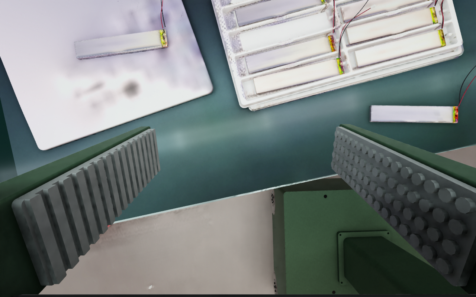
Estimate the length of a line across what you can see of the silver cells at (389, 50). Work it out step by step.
Actual span ≈ 12.7 cm
Edges: (355, 59), (444, 37)
Span in pixels = √((444 − 355)² + (59 − 37)²) = 92 px
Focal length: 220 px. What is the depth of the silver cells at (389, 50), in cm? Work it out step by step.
Depth = focal length × actual span ÷ span in pixels = 220 × 12.7 ÷ 92 = 30.4 cm
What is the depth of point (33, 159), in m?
0.315
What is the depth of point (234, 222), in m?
1.069
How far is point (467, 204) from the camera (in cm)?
4.3
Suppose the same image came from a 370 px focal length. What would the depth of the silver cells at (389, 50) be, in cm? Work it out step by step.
Depth = focal length × actual span ÷ span in pixels = 370 × 12.7 ÷ 92 = 51.1 cm
